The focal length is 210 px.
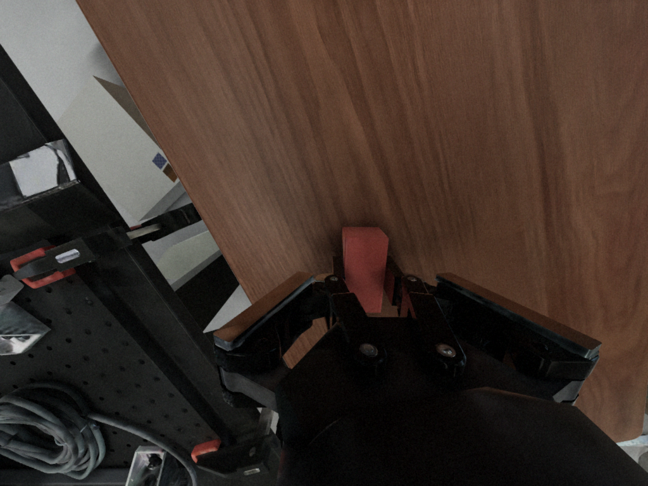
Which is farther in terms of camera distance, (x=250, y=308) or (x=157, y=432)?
(x=157, y=432)

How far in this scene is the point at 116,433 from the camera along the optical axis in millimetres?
254

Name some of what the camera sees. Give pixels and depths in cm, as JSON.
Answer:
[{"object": "coiled grey cable", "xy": [19, 443], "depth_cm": 23.9}]

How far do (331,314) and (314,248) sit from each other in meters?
0.082

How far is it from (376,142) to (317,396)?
151 millimetres

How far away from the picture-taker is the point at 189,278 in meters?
0.363

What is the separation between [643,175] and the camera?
0.153m

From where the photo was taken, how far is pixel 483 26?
0.128 metres

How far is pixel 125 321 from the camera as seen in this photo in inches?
8.14

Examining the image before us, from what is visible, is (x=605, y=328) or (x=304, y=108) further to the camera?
(x=605, y=328)

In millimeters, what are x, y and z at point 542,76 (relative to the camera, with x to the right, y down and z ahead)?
(140, -107, 136)

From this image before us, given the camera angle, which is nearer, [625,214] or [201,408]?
[625,214]

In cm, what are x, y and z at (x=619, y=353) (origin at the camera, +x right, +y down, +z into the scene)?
(28.6, 10.7, 20.4)

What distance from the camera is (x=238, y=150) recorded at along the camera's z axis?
0.153 m

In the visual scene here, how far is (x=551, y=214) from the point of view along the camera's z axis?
16.3cm

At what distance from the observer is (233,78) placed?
0.457 ft

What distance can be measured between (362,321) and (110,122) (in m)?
1.053

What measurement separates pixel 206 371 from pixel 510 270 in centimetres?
31.9
